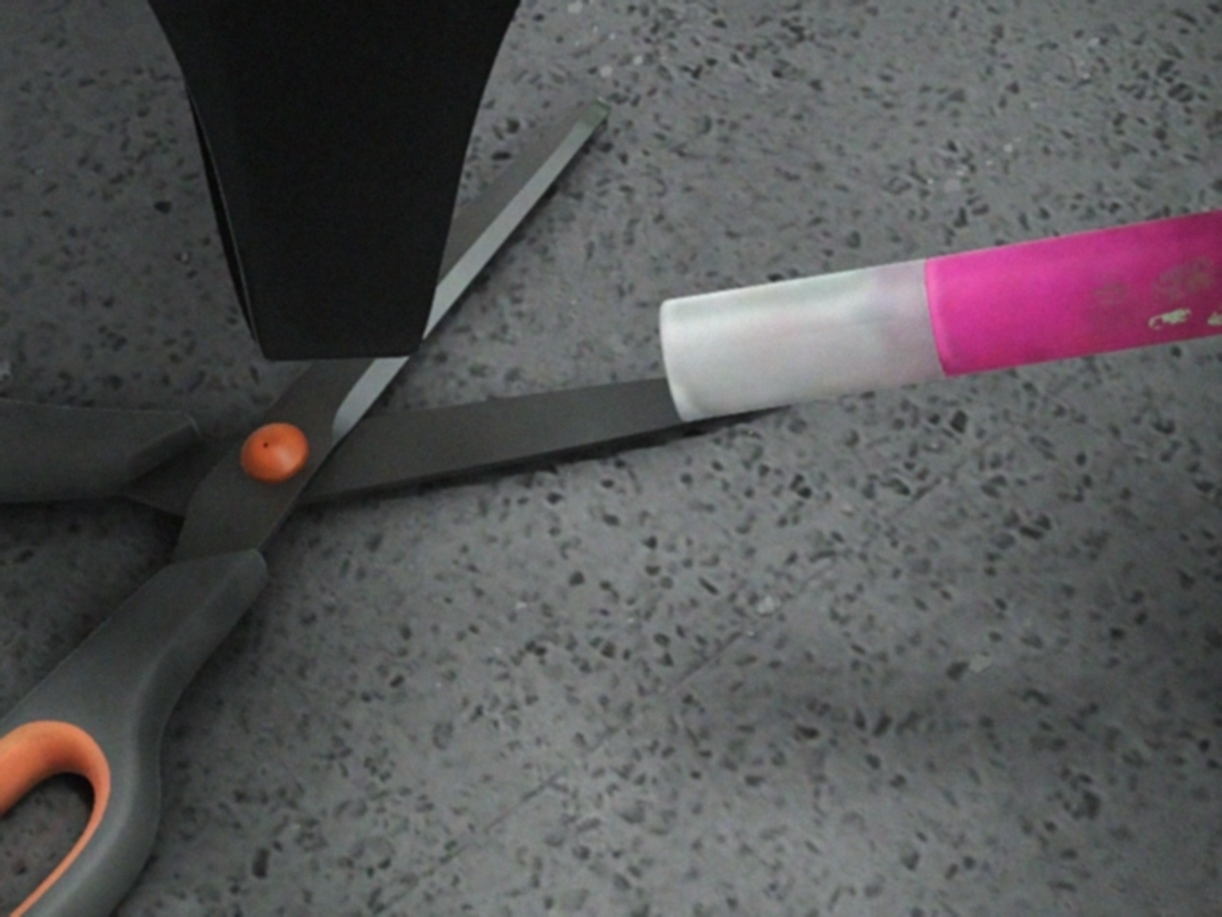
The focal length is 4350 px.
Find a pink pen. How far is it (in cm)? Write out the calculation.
Location: (1095, 303)
Opposite edges: (1070, 234), (1090, 354)
Span in the image = √((1090 - 1070)² + (354 - 234)²) = 122 px
Actual span ≈ 1.5 cm
Distance from the camera = focal length × actual span / span in the image = 4350 × 1.5 / 122 = 53.5 cm
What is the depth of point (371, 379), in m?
0.651
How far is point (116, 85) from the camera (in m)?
0.708
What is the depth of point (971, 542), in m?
0.617
